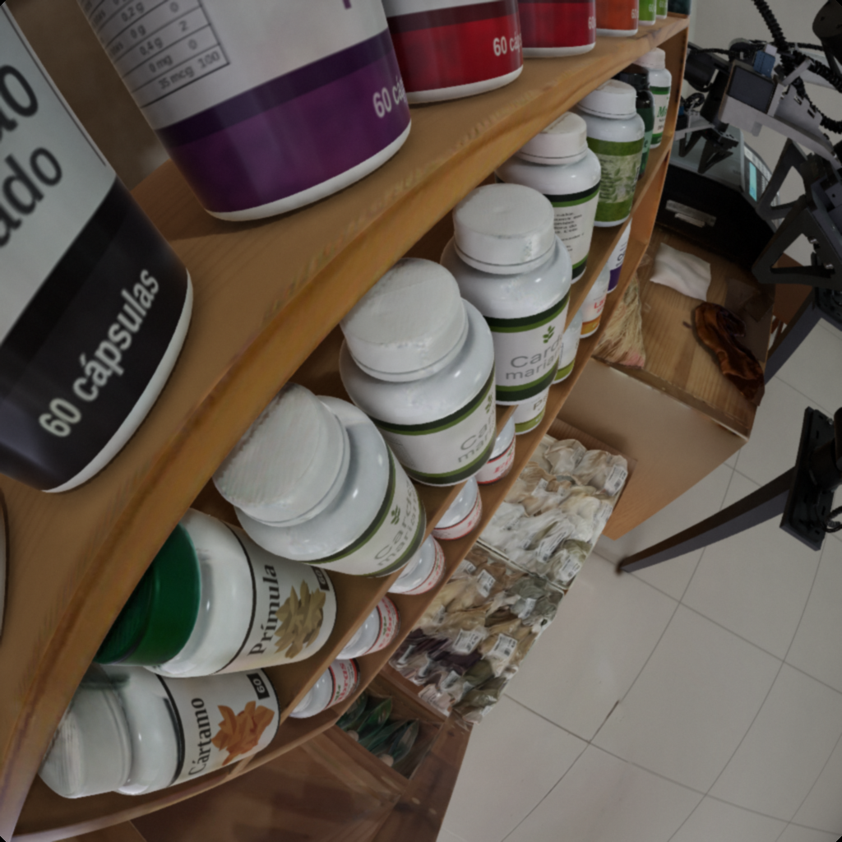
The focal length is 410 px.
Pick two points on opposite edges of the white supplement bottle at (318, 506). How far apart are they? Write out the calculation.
Real size ≈ 5.6 cm
Opposite edges: (279, 556), (379, 431)
Size in the image = √((379 − 279)² + (556 − 431)²) = 160 px
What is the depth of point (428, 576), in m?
0.308
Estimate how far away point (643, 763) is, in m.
0.981
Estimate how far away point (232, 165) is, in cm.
7.0
